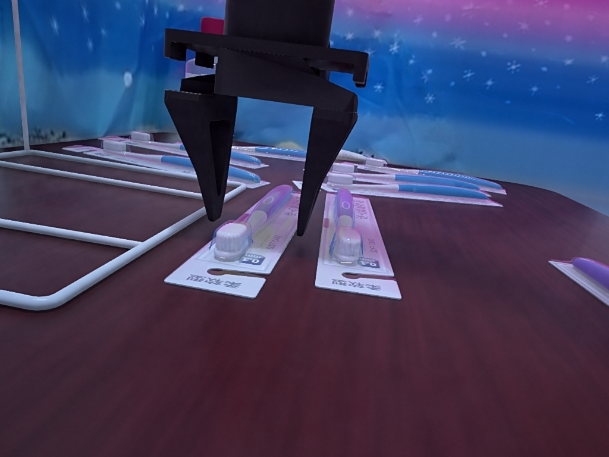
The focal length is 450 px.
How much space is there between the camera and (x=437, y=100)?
2.301 ft

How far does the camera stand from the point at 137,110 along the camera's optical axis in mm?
672

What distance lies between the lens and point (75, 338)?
14.4cm

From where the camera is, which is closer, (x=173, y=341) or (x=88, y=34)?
(x=173, y=341)

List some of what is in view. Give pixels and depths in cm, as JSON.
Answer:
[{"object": "blue toothbrush packet", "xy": [440, 192], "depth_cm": 47.9}, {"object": "purple toothbrush packet", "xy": [254, 247], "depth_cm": 23.9}, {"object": "white wire rack", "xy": [85, 283], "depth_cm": 17.4}]

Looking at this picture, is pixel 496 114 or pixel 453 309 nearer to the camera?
pixel 453 309

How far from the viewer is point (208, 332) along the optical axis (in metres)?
0.158

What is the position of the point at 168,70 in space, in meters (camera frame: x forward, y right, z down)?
(0.724, -0.220, -0.255)

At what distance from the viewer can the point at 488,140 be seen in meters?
0.705

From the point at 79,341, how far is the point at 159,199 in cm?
19.4

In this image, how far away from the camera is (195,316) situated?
0.168 m

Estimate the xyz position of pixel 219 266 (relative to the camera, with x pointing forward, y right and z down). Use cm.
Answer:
(21.5, -4.1, 1.8)

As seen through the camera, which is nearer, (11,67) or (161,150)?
(11,67)

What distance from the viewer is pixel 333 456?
11.0cm

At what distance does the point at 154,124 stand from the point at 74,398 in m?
0.678

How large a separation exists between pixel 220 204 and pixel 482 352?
0.563ft

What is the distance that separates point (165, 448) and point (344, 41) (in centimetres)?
68.9

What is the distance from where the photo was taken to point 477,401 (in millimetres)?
139
